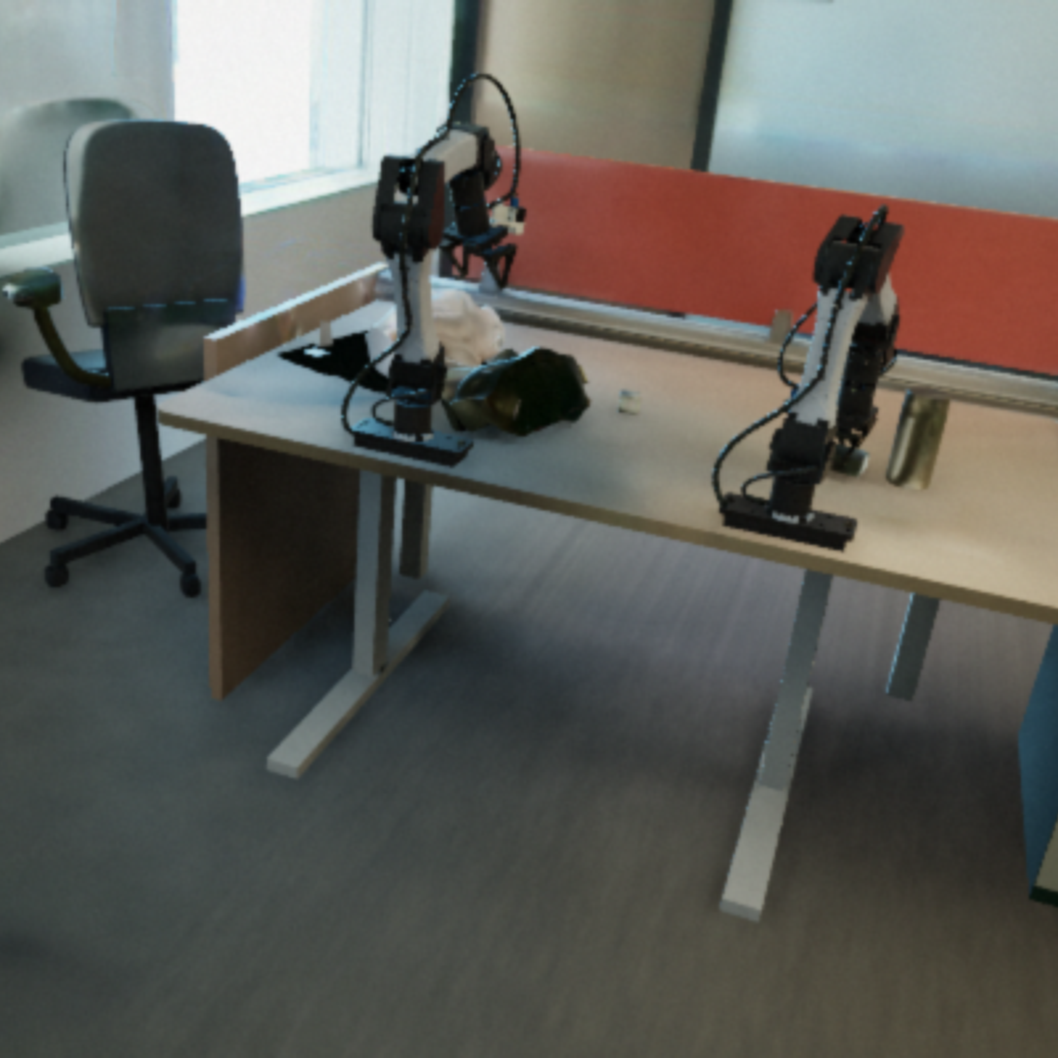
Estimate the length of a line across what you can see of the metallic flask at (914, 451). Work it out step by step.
True size ≈ 17.0 cm
Endpoints: (905, 489), (930, 389)
Size in the image = √((930 − 905)² + (489 − 389)²) = 103 px
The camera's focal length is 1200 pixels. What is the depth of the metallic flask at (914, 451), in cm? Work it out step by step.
Distance from the camera = focal length × true size ÷ size in the image = 1200 × 17.0 ÷ 103 = 198.1 cm
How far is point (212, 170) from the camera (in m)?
2.87
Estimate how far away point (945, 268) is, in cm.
244.4
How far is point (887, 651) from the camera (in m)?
3.02
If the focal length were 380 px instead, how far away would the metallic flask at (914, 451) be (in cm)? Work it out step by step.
Distance from the camera = focal length × true size ÷ size in the image = 380 × 17.0 ÷ 103 = 62.7 cm
